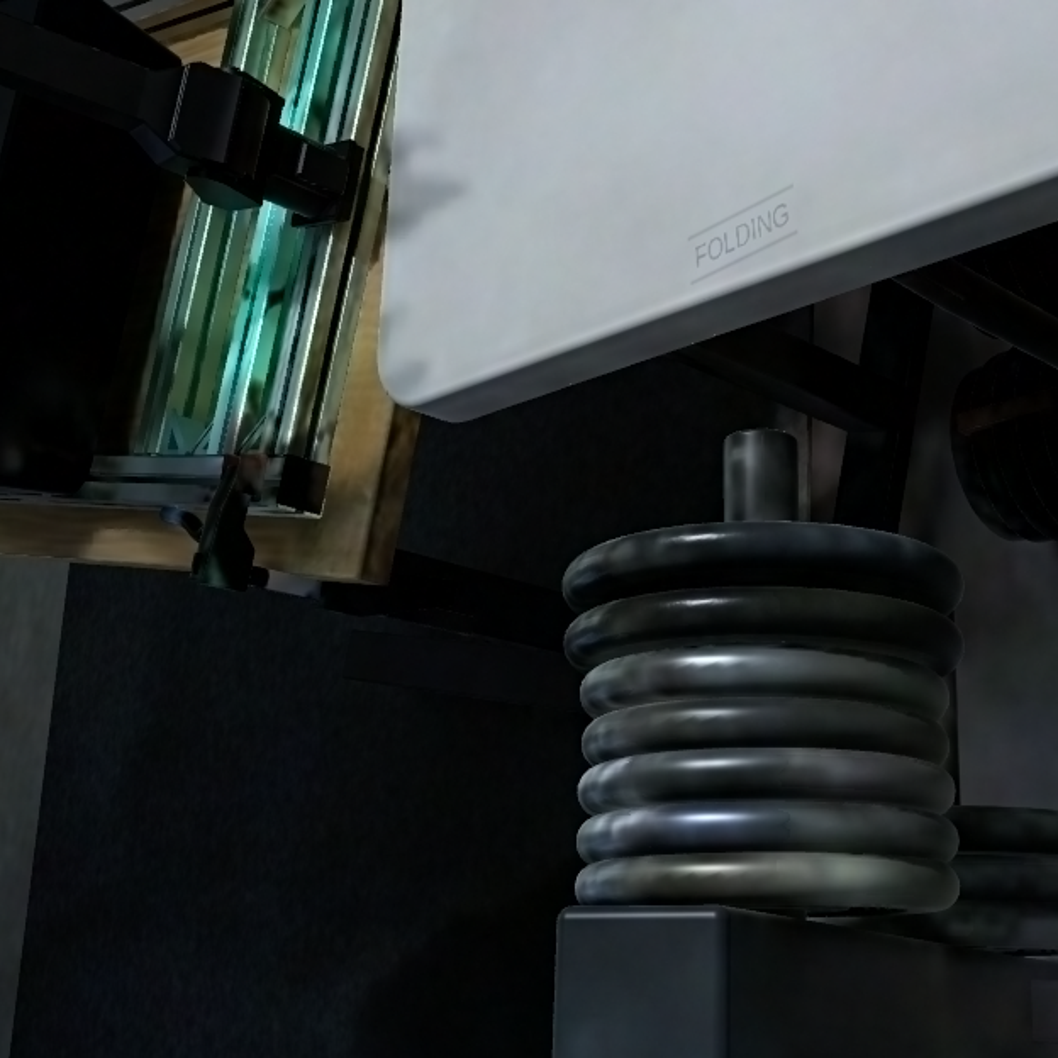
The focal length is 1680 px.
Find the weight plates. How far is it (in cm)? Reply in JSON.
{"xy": [762, 826], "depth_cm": 48.2}
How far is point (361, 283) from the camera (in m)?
1.32
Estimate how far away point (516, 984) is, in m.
2.09
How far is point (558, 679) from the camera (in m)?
2.03
